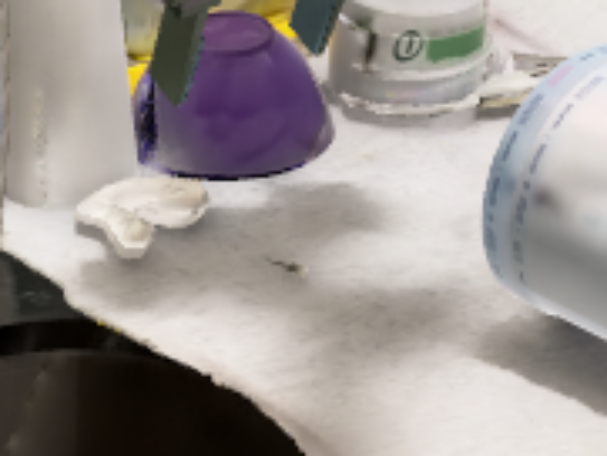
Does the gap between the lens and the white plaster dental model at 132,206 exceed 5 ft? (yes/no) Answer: Yes
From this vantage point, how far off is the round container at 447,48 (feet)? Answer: 7.9 ft
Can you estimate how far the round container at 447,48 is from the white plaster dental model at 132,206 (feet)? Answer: 0.7 ft
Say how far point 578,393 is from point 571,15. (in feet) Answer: 1.3 ft
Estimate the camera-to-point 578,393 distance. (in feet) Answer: 7.1 ft
